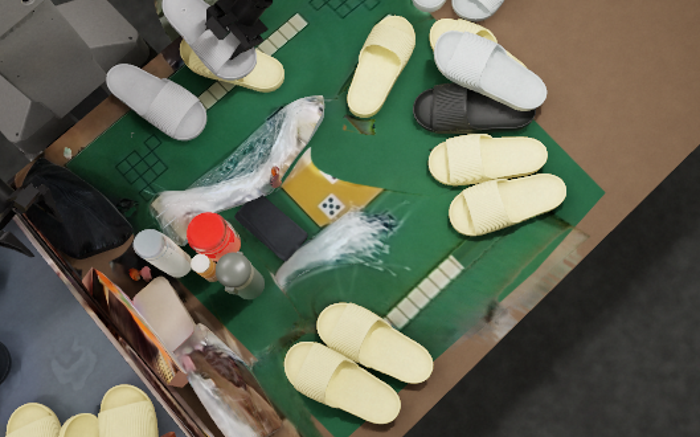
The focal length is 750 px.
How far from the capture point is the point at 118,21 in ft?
7.176

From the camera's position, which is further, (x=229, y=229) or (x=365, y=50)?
(x=365, y=50)

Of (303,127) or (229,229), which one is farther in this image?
(303,127)

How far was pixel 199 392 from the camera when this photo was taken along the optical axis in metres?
1.510

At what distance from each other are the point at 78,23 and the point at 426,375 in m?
1.407

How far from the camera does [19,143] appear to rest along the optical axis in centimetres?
213.3

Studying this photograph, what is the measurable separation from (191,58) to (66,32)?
27.5 centimetres

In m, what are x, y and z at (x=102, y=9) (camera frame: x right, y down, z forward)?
(-0.729, -0.614, 2.191)

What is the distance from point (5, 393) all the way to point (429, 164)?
98.6 centimetres

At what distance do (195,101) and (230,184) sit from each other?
209 mm

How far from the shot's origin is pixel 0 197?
1391mm

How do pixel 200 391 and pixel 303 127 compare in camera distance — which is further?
pixel 303 127

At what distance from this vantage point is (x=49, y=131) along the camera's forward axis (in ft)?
7.163

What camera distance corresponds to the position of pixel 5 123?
2.124 meters

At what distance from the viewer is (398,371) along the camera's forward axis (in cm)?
155.0

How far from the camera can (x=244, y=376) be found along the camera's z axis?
61.12 inches

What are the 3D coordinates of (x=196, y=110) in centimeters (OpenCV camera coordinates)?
(-35.1, -24.6, 170.7)

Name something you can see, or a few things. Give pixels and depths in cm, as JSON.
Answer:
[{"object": "white slipper", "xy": [167, 99], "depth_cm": 165.3}, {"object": "snack bag", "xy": [136, 323], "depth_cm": 145.7}, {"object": "black phone", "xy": [275, 233], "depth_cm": 164.1}]
